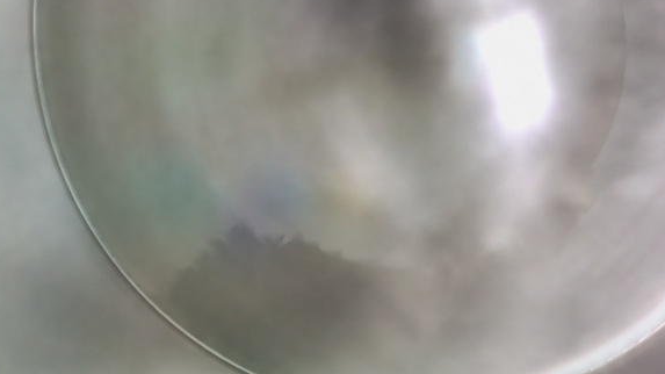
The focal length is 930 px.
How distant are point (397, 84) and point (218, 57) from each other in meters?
0.02

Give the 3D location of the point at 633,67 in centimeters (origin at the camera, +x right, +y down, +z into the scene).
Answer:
(2.6, -1.0, 8.0)

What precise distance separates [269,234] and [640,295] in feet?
0.10

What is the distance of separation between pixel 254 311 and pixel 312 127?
0.069ft

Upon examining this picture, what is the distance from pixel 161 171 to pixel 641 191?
3.9 cm

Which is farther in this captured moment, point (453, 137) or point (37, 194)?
point (453, 137)

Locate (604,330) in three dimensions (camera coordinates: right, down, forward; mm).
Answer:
(20, 10, 67)

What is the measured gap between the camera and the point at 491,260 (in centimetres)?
8.1

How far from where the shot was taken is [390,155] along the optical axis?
0.287 feet

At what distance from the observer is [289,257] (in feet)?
0.27

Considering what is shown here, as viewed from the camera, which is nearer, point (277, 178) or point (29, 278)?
point (29, 278)

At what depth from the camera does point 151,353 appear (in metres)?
0.07

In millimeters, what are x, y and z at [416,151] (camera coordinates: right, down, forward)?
(8, -3, 87)

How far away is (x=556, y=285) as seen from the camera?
0.248 feet

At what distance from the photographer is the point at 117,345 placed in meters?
0.07

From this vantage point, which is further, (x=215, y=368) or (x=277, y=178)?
(x=277, y=178)

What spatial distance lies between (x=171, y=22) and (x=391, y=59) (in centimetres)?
2.1

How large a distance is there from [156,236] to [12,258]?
11mm

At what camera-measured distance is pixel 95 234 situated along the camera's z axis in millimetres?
64

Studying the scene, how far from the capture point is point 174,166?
0.08m

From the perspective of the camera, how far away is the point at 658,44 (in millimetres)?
77
